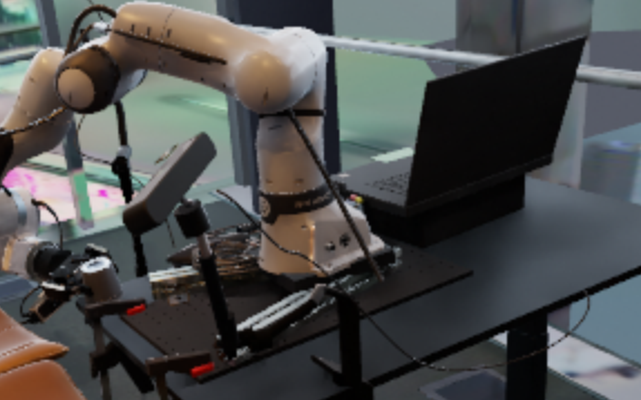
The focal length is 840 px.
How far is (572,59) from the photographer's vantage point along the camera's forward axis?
5.562 feet

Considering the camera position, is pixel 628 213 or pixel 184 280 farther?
pixel 628 213

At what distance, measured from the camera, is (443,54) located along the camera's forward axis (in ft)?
8.724

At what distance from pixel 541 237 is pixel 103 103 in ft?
2.820

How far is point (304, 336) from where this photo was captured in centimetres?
134.6

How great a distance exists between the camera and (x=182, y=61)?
1.365 m

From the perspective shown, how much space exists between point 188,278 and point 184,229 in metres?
0.682

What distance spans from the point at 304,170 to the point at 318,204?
64 mm

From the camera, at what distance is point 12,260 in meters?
1.549

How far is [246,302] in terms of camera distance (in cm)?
147.7

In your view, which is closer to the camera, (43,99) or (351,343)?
(351,343)

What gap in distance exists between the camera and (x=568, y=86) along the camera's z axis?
68.06 inches

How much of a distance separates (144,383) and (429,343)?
54.2 centimetres

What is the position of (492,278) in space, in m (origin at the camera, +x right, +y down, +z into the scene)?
(0.296, 0.139, 1.528)

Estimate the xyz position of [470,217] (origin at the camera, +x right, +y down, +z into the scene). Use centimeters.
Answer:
(29.0, 3.8, 173.1)

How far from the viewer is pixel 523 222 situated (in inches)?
69.48

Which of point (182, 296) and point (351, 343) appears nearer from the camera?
point (351, 343)
